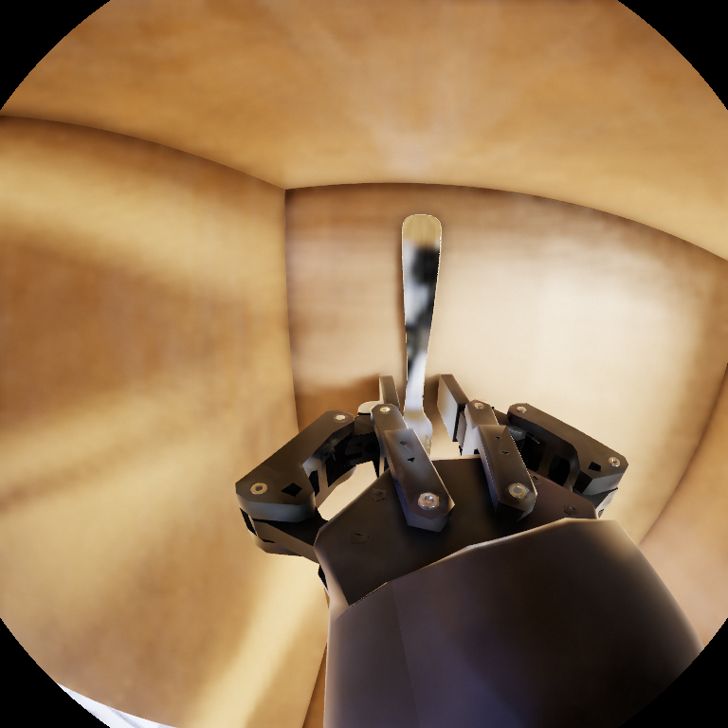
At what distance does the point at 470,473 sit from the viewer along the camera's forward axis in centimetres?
8.9

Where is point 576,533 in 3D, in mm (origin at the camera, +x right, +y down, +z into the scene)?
(33, 26, 35)

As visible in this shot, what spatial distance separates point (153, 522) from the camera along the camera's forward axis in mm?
69

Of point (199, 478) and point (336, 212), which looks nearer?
point (199, 478)

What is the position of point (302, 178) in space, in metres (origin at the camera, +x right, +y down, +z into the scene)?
(-0.030, -0.090, 0.127)

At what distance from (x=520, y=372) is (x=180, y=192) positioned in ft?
0.597

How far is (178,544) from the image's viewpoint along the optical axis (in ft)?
0.258

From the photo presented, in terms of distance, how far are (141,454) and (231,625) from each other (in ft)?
0.348

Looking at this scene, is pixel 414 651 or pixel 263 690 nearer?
pixel 414 651

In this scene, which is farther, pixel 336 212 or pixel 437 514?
pixel 336 212

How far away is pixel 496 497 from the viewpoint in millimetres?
72

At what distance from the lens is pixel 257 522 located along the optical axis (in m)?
0.077

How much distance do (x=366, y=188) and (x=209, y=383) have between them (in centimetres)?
12.0

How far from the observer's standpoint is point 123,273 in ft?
0.193

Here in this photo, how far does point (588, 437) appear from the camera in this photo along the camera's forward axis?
0.312ft

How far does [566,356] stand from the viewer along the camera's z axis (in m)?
0.153

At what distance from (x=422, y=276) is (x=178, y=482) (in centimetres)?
13.7

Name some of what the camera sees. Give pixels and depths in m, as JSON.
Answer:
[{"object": "knife", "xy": [415, 238], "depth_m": 0.141}]
